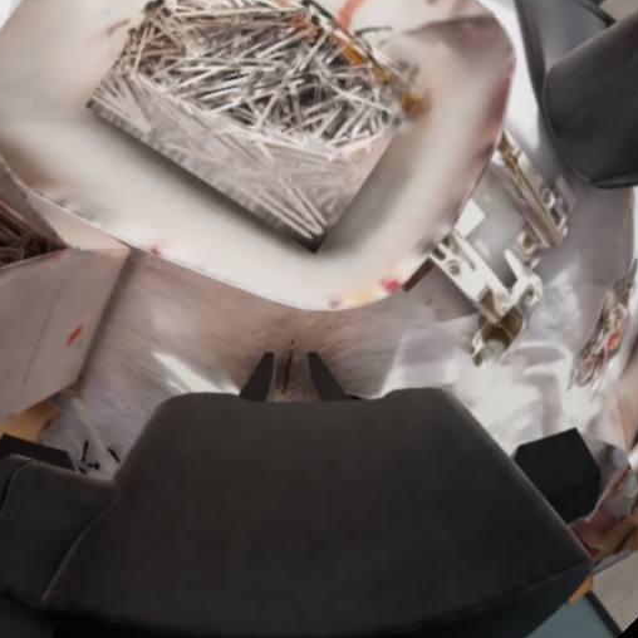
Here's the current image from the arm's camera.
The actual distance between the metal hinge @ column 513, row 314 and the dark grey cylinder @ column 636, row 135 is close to 11.4 centimeters.
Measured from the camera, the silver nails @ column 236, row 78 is 11.8 centimeters away.
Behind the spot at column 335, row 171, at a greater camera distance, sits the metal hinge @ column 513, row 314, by 2.6 centimeters.
